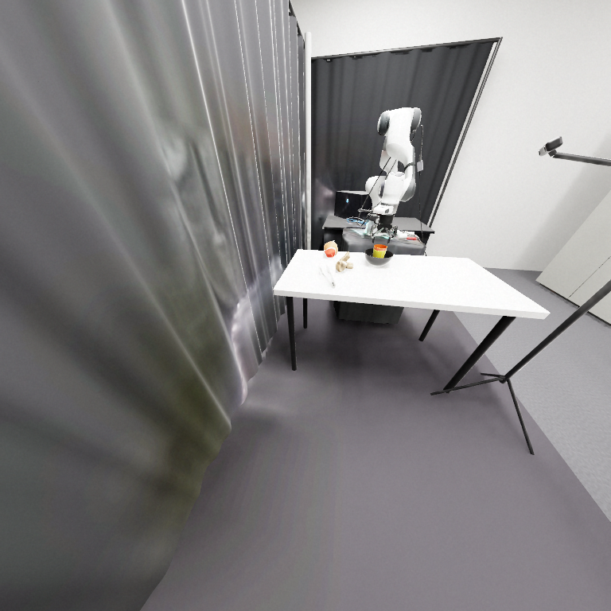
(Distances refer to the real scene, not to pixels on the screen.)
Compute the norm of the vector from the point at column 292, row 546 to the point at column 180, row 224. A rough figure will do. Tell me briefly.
Roughly 1.30 m.
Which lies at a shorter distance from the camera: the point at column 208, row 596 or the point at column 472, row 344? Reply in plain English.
The point at column 208, row 596, by the look of it.
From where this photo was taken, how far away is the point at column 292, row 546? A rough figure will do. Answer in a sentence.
The camera is 0.74 m from the point at column 292, row 546.
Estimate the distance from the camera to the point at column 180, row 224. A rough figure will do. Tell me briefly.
Roughly 0.59 m.
